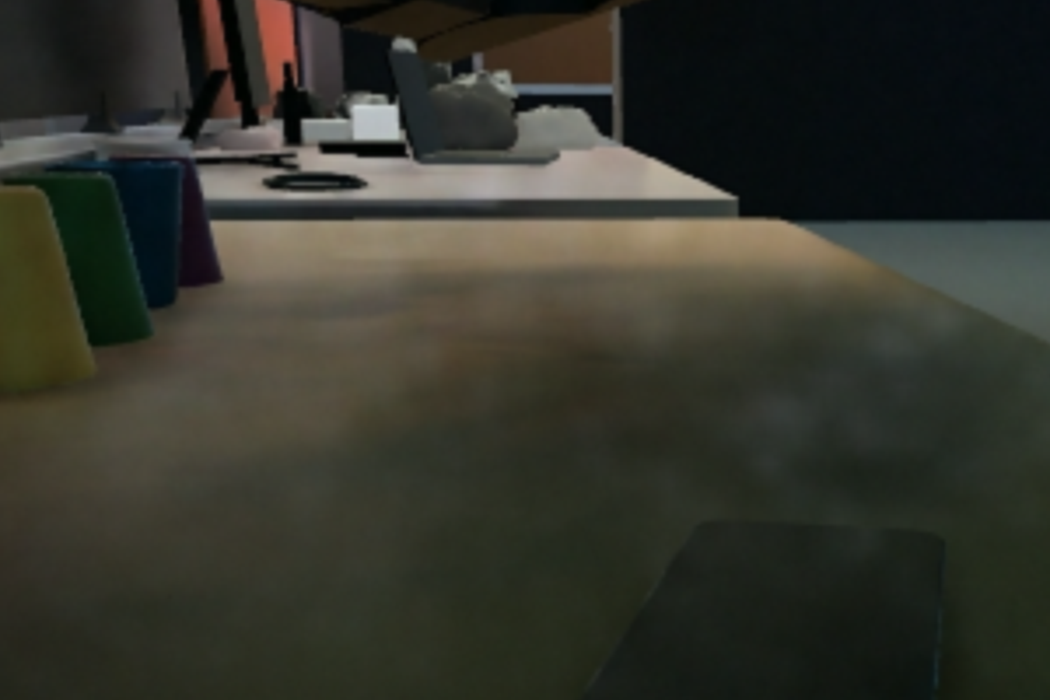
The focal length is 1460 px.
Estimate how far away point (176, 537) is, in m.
0.434
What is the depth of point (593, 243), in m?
1.274
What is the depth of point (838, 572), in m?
0.383
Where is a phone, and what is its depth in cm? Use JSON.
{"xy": [855, 607], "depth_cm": 35.7}
